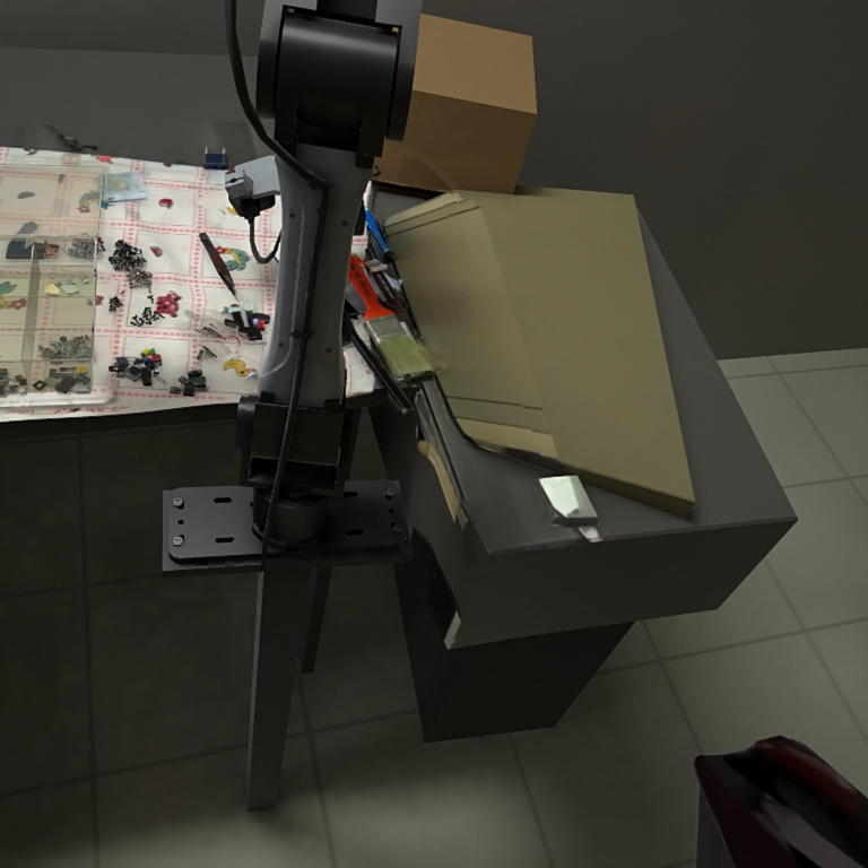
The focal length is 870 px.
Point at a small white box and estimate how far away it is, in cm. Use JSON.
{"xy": [564, 492], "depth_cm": 82.9}
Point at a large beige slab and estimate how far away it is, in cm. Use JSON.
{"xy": [688, 520], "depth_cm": 85.0}
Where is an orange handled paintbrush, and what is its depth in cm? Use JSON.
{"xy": [413, 355], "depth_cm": 90.6}
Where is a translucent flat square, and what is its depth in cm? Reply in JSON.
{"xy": [131, 184], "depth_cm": 100.0}
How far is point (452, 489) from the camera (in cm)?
83.5
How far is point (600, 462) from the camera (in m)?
0.847
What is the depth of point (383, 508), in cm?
77.7
